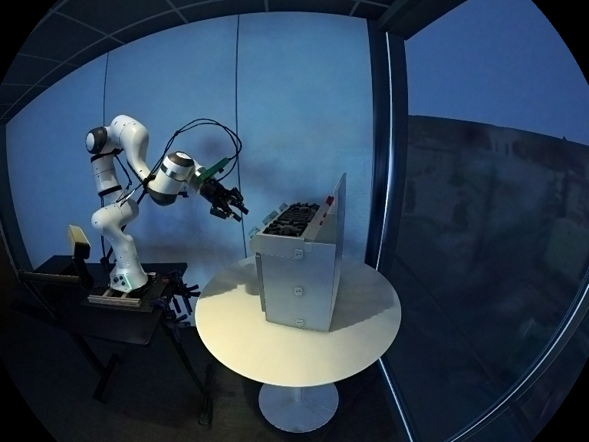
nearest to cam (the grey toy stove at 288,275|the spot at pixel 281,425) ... the grey toy stove at 288,275
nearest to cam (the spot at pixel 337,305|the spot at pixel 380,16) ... the spot at pixel 337,305
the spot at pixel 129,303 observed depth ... 741 mm
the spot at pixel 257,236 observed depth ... 679 mm
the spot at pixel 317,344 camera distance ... 682 mm
